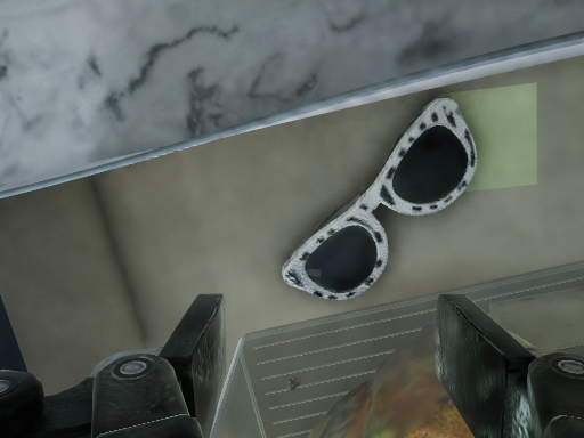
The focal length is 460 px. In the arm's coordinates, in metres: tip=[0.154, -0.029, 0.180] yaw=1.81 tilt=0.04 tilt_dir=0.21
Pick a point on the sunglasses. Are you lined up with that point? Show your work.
Sunglasses: at (426, 143)
Where the gripper would land: (311, 221)
Gap right in the image ≈ 0.053 m
Gap up in the image ≈ 0.042 m
Image right, in the arm's axes = (cos(yaw), sin(yaw)) = (cos(1.81), sin(1.81)) = (-0.237, 0.972)
Image up, in the arm's axes = (-sin(yaw), cos(yaw)) = (-0.972, -0.237)
Move = gap right × image right + gap up × image up = 0.053 × (-0.237, 0.972) + 0.042 × (-0.972, -0.237) = (-0.053, 0.042) m
Target = tip + move = (0.154, -0.029) + (-0.053, 0.042) = (0.101, 0.013) m
Distance to move = √((-0.053)² + 0.042²) = 0.068 m
Lined up (within 0.02 m)? 0.068 ≥ 0.02, so no
